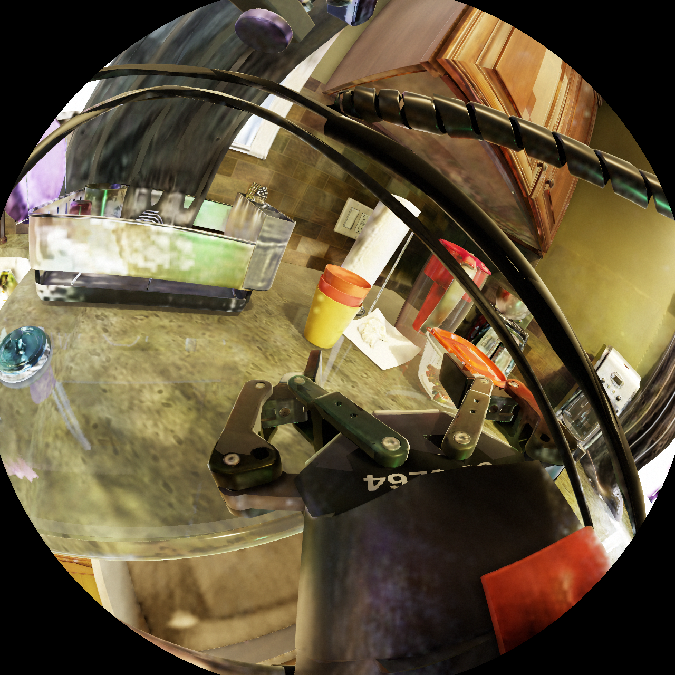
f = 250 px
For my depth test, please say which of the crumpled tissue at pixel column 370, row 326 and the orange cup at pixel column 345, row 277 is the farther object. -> crumpled tissue
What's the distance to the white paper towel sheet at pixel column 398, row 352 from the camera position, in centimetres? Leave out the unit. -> 50.2
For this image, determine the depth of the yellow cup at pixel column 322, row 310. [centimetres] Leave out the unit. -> 35.6
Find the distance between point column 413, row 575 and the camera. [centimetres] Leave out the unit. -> 2.2
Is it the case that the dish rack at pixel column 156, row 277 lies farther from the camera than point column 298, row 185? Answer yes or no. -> No
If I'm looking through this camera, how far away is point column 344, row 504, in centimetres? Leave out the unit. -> 5.5
